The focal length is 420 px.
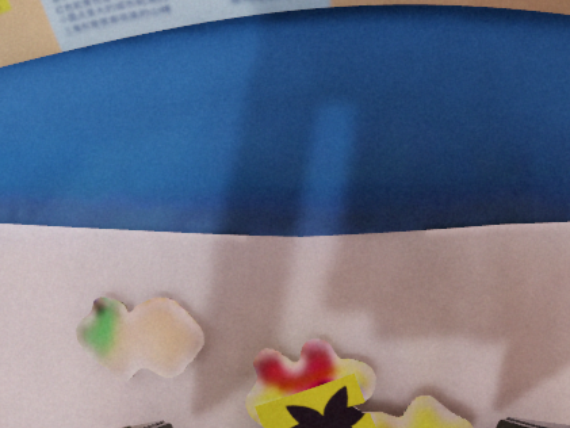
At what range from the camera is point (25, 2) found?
0.114 metres

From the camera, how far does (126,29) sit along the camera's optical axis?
4.99 inches

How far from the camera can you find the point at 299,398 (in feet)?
0.341

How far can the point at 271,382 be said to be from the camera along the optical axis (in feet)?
0.347

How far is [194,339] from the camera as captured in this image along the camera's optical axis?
0.110m

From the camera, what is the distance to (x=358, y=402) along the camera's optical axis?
10.2 cm

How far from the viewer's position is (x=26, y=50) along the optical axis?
0.131 m

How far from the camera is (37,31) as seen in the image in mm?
125

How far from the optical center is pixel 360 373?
104 millimetres

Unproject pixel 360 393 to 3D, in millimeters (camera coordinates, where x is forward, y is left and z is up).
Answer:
(103, -19, -48)
